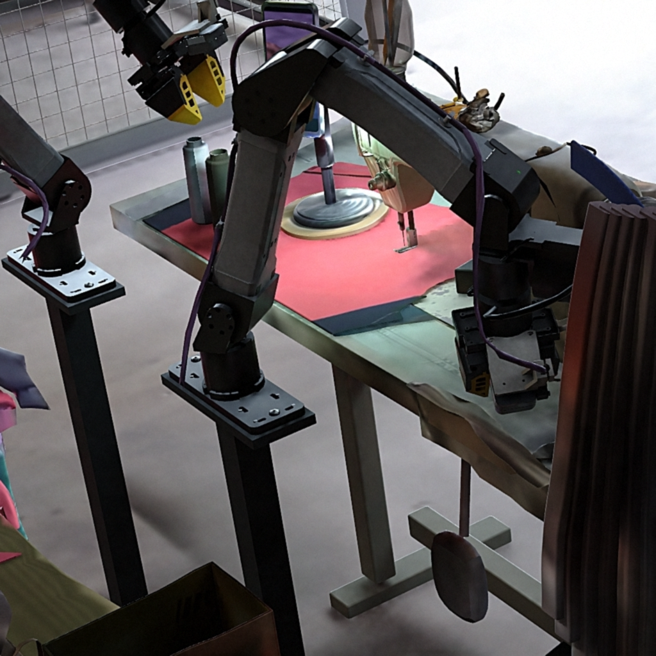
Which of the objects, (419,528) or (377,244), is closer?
(377,244)

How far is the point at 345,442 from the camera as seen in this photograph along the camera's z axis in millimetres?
2898

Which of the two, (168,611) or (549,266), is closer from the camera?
(549,266)

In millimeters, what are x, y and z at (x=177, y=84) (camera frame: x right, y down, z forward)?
(-188, -303, 2394)

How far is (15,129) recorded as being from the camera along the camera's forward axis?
2.375 meters

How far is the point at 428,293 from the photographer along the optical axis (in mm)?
2310

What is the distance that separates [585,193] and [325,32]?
0.340 m

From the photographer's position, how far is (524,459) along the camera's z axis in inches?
75.96

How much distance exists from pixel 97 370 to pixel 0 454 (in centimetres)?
34.6

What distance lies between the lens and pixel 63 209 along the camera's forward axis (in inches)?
95.63

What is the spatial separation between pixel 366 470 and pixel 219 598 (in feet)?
2.741

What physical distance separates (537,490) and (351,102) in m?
0.434

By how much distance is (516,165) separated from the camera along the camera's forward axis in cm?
189.1

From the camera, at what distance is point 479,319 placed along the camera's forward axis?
6.082 feet

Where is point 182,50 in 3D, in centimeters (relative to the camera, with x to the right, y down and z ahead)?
(-18.4, -35.0, 242.2)

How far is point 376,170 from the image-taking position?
7.727 ft

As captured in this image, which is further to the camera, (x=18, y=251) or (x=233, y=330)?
(x=18, y=251)
